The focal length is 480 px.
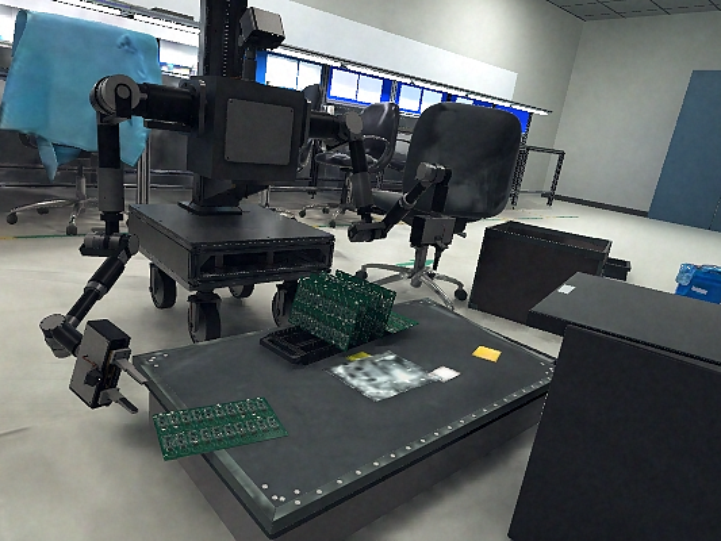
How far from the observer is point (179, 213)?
160.7 cm

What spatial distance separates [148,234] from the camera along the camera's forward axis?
1501 millimetres

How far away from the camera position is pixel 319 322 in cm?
126.0

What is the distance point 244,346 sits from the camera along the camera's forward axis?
119.6 centimetres

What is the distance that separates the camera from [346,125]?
166.7cm

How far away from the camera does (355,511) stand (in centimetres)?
88.4

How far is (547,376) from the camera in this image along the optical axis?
1.296 metres

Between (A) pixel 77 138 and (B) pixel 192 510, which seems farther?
(A) pixel 77 138

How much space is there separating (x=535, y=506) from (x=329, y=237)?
3.162 ft

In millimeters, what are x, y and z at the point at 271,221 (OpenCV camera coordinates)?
(-317, -174, 1686)

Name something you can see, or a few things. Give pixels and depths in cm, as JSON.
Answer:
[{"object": "green circuit board panel", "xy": [273, 419], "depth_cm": 92.0}, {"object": "black slotted rack", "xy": [299, 342], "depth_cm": 126.4}, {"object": "black box", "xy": [637, 306], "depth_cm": 98.5}]

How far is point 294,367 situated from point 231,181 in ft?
2.042

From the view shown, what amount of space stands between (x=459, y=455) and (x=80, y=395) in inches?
32.14

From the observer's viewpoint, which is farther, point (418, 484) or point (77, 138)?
point (77, 138)

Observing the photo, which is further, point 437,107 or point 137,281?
point 137,281

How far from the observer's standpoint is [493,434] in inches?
47.20

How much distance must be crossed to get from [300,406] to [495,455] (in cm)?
53.6

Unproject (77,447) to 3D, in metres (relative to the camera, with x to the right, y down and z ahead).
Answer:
(-0.604, 0.377, 0.996)
